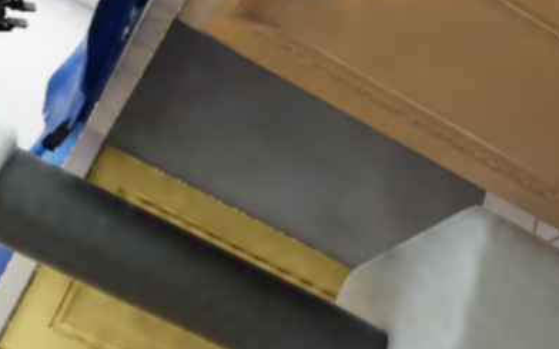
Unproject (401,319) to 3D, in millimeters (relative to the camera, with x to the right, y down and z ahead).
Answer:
(178, 212, 1338)

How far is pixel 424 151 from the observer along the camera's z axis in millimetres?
1341

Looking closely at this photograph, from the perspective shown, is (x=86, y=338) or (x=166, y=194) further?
(x=166, y=194)

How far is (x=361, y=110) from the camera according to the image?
4.283 feet

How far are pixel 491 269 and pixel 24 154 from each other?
647mm

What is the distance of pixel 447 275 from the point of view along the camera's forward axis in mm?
1265

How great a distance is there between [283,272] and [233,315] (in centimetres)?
42.9

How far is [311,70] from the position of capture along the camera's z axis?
1.263 m

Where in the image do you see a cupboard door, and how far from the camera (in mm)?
(514, 60), 1095 mm

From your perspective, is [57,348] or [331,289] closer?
[57,348]

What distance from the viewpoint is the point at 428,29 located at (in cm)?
110.2

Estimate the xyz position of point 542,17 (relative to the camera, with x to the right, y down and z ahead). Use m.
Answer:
(0.298, -0.178, 1.018)

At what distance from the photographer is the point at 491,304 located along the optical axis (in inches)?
47.74

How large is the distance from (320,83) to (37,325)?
0.620 m

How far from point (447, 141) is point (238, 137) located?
1.860ft

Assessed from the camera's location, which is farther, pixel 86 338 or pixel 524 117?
pixel 86 338

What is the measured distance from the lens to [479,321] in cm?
119.7

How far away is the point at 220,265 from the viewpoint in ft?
4.206
